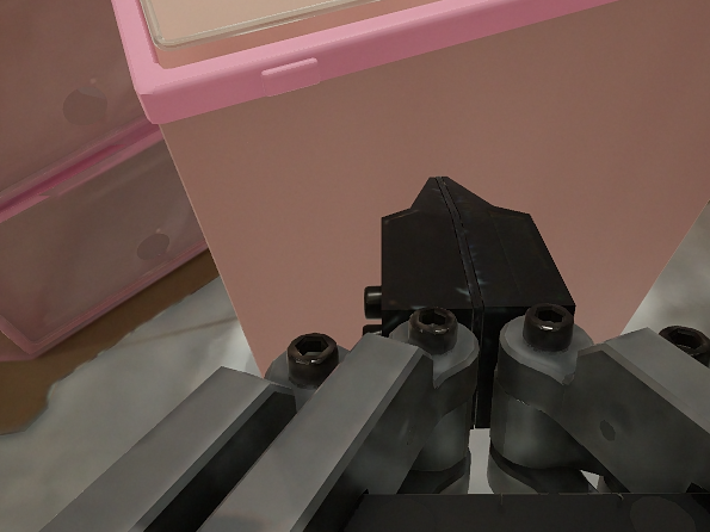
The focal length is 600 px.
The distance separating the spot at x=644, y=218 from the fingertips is 15 cm.
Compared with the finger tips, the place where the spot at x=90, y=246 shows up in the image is lower.
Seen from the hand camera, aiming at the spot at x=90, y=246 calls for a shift down.
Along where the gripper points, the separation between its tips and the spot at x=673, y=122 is 7 cm.
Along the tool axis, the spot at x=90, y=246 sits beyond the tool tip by 21 cm.
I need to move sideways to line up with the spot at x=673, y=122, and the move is 8 cm right.
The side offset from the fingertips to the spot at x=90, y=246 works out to 19 cm left.
